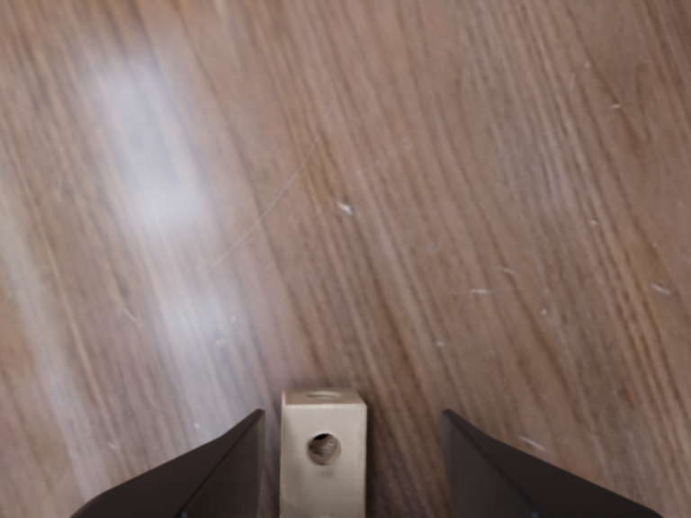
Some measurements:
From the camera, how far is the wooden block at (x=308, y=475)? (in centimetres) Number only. 18.9
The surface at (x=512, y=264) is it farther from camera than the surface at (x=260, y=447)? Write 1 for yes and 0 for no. 1
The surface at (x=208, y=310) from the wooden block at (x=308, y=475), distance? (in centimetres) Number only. 7.4
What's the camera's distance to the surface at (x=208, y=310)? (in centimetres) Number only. 21.6
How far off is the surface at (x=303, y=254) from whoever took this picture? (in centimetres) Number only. 22.1
